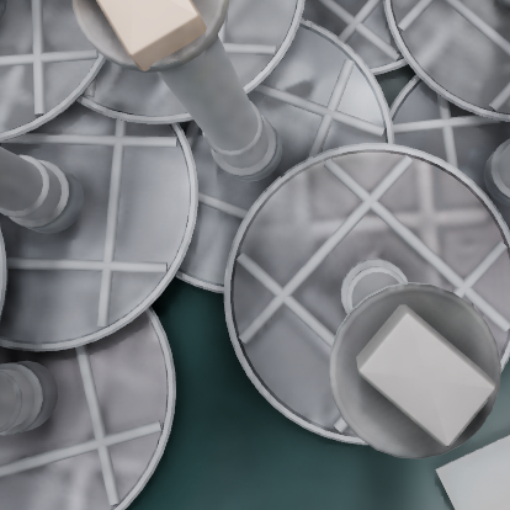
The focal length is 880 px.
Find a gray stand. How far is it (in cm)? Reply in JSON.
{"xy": [317, 283], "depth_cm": 28.4}
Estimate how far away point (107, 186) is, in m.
0.288
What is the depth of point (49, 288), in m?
0.281
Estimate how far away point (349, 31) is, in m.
0.302
